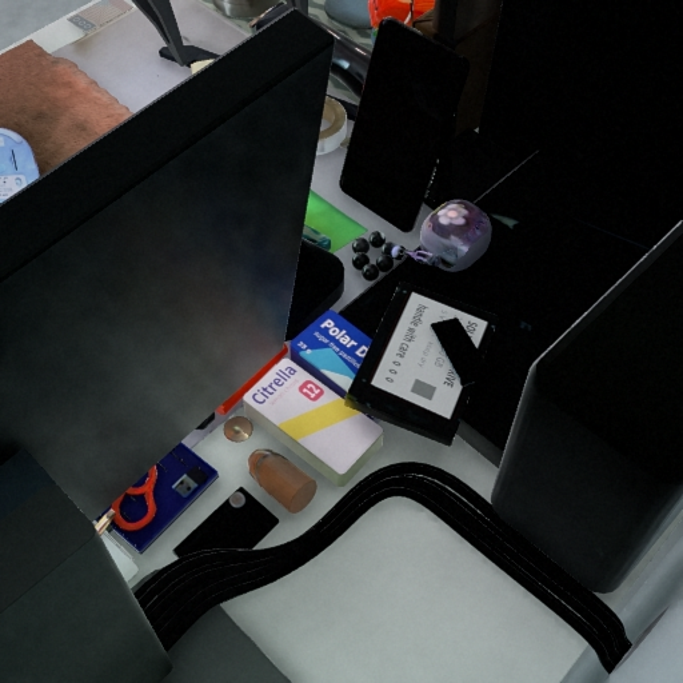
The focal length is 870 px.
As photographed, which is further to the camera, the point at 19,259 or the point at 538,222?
the point at 538,222

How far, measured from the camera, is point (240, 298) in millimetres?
413

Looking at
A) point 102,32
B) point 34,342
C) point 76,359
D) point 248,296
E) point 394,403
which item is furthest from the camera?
point 102,32

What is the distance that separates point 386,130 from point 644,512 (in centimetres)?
34.1

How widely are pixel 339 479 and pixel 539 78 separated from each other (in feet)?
1.11

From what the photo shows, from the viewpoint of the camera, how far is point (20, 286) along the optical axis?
10.24 inches

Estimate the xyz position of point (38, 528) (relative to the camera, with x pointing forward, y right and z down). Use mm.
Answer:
(318, -111, 69)

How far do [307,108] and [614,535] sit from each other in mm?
271

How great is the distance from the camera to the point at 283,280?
44.4 cm

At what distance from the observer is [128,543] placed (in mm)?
521

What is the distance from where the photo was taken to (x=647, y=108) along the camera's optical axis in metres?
0.60

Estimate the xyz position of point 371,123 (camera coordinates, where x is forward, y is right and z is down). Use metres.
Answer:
(0.640, 0.022, -0.161)

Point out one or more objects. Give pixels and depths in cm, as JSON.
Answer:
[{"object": "solid state drive", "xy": [419, 375], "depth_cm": 54.4}, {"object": "phone", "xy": [396, 123], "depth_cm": 62.5}, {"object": "white candy box", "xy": [318, 419], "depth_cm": 55.4}]

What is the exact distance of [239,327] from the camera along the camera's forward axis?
1.443 feet

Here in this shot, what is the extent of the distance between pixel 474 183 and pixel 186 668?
16.45 inches

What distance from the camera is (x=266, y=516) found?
1.751 ft

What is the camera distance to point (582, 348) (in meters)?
0.43

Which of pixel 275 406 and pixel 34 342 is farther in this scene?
pixel 275 406
